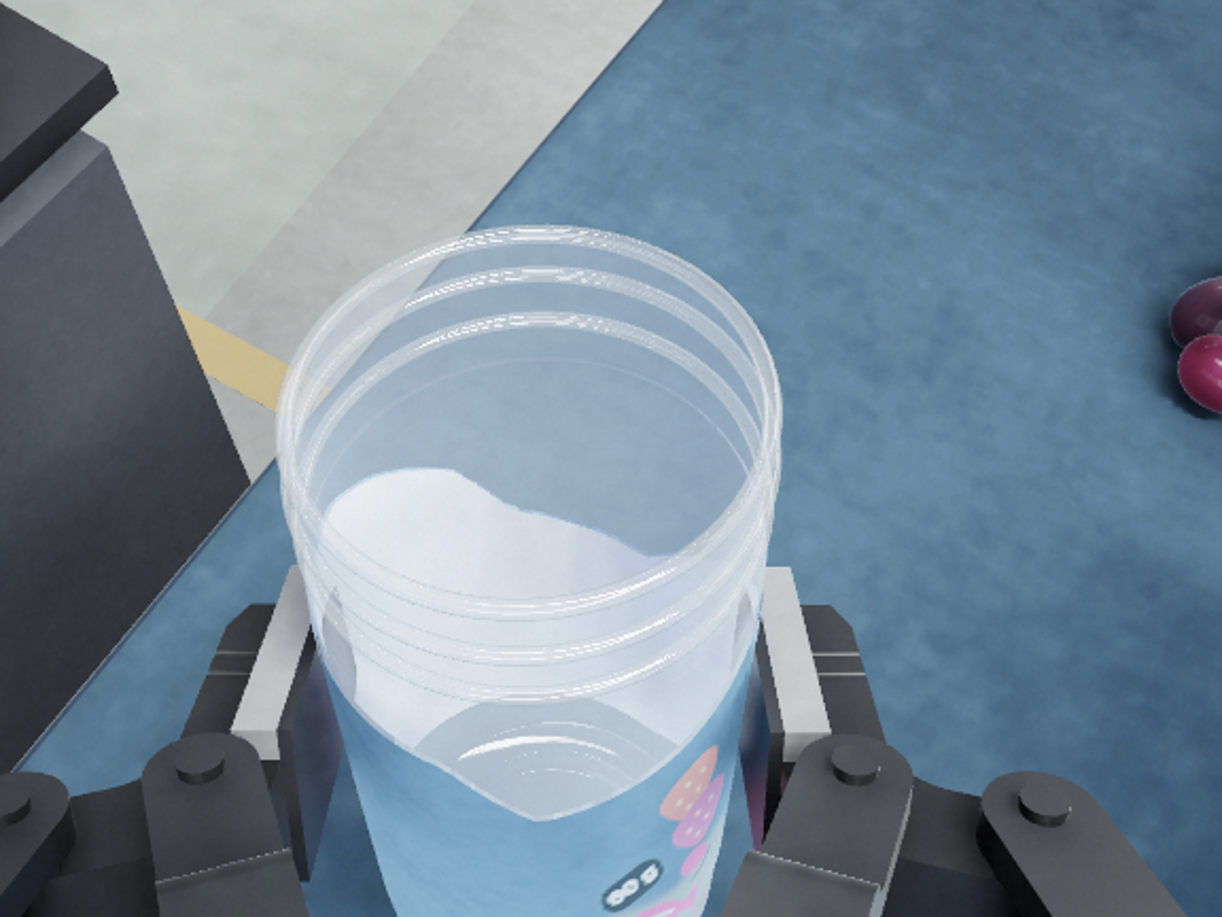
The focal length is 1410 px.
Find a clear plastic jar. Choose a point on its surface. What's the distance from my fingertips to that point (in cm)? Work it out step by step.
Where the fingertips would meet: pixel (542, 638), depth ≈ 18.8 cm
Clear plastic jar: pixel (605, 635), depth ≈ 13.6 cm
Ahead = object depth - fingertip depth = 13.6 - 18.8 = -5.2 cm
Right of the fingertips ≈ 0.8 cm
Down from the fingertips ≈ -0.7 cm
Straight-line distance = sqrt(ahead^2 + right^2 + down^2) = sqrt((-5.2)^2 + 0.8^2 + (-0.7)^2) = 5.3 cm
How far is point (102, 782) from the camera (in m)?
0.293
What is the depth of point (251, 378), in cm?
120.5
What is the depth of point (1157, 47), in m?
0.395
